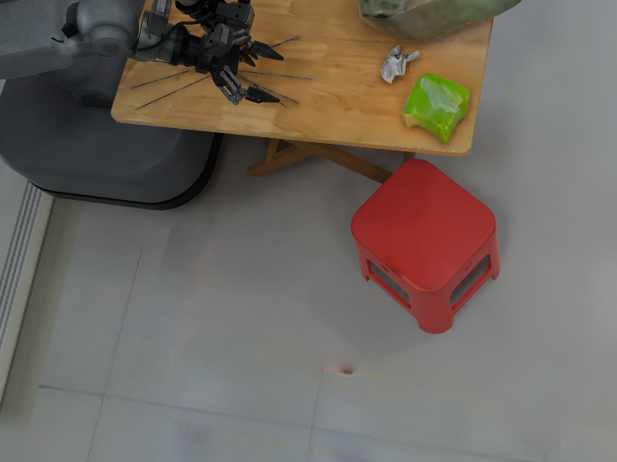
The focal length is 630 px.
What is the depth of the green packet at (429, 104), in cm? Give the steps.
True span ≈ 10.9 cm
Endpoints: (408, 95), (461, 118)
Span in the image = √((461 - 408)² + (118 - 95)²) = 58 px
Distance from the camera = focal length · true span / span in the image = 630 · 10.9 / 58 = 118.4 cm
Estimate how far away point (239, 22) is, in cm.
112.6
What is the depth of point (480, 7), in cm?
116.8
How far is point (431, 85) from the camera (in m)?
1.18
